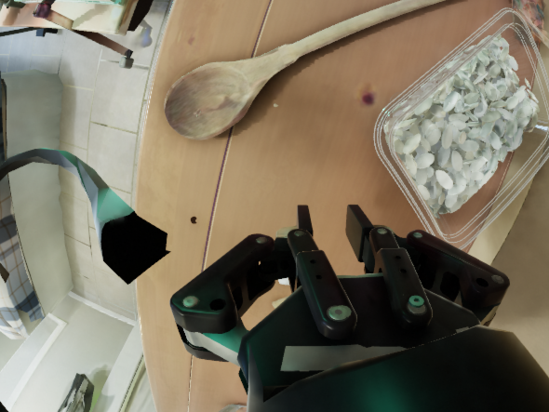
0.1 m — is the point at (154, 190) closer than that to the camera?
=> No
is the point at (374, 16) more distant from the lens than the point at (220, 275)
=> Yes
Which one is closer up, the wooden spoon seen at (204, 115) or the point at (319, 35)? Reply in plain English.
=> Between the wooden spoon seen at (204, 115) and the point at (319, 35), the one that comes first in depth is the point at (319, 35).
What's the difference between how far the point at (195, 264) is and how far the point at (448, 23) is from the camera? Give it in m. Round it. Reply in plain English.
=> The camera's distance to the point at (195, 264) is greater than its distance to the point at (448, 23) by 0.11 m.
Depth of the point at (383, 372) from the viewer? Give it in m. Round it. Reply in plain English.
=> The point at (383, 372) sits 0.03 m from the camera.
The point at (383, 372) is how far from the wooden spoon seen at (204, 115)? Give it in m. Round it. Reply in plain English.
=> Measured point to point, the wooden spoon seen at (204, 115) and the point at (383, 372) are 0.21 m apart.
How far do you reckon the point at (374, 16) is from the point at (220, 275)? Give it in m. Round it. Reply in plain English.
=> A string stretched from the point at (374, 16) to the point at (220, 275) would measure 0.21 m.
